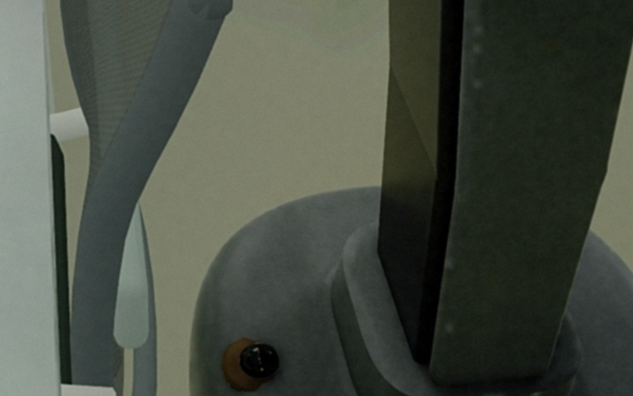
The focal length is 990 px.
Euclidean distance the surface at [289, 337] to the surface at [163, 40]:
0.631 metres
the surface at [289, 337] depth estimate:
1.052 metres
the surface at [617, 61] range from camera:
0.678 metres
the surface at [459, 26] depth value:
0.661 metres
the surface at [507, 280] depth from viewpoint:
0.836 metres
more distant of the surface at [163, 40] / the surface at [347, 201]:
the surface at [347, 201]
